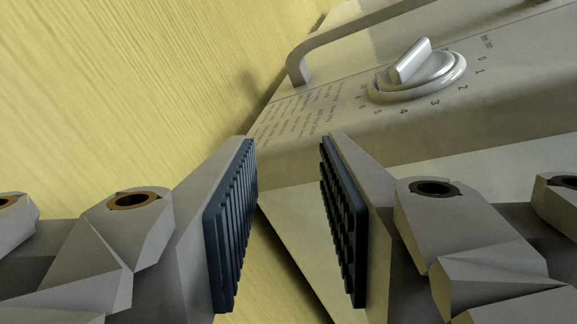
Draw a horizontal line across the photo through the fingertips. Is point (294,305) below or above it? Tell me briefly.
Point (294,305) appears below the fingertips in the photo.
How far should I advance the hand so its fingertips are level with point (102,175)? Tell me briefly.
Looks like 0.051 metres.
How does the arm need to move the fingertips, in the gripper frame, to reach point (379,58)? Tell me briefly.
0.068 metres to the right, 0.033 metres up and 0.160 metres forward.
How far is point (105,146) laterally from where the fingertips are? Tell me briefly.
About 0.089 metres to the left.
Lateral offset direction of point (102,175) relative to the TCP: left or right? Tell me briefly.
It's left for point (102,175).
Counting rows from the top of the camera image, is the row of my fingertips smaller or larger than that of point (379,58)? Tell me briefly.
The row number is larger for the fingertips.
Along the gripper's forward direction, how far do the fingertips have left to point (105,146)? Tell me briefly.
Still 0.059 metres.
